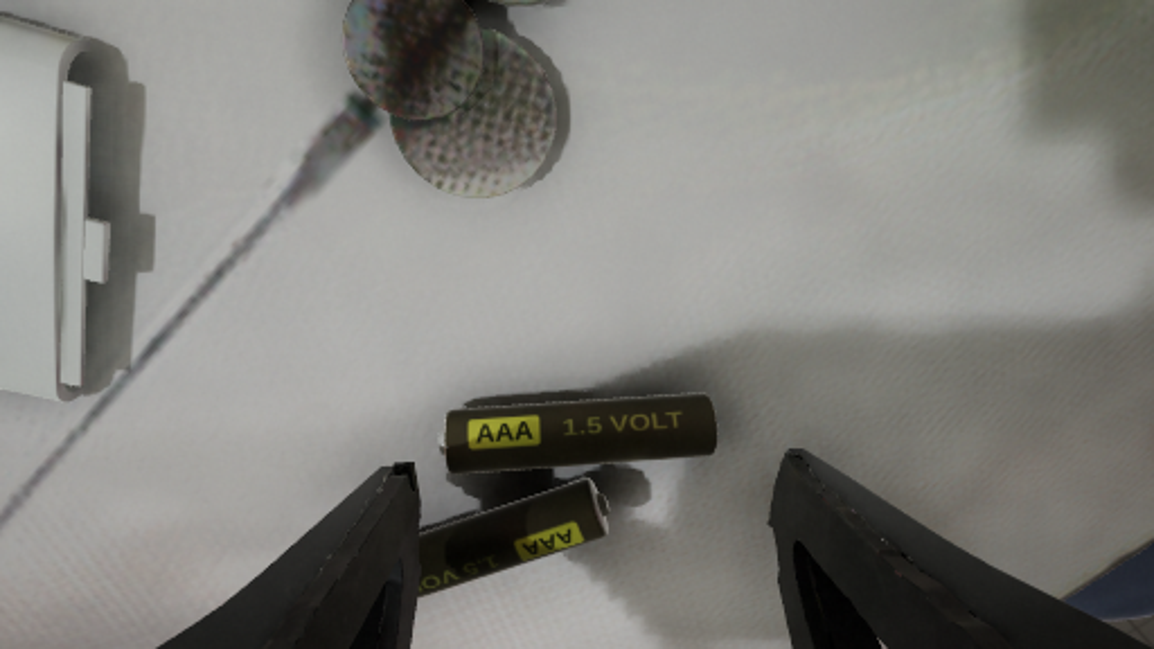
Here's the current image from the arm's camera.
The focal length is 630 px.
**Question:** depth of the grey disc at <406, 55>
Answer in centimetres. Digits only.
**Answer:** 8.1

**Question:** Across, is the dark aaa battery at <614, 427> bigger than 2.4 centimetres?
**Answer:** No

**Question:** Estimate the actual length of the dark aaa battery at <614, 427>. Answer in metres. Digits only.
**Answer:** 0.043

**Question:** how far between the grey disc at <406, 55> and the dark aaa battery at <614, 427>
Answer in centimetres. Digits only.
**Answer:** 6.0

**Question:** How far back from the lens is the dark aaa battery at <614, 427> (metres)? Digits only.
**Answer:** 0.099

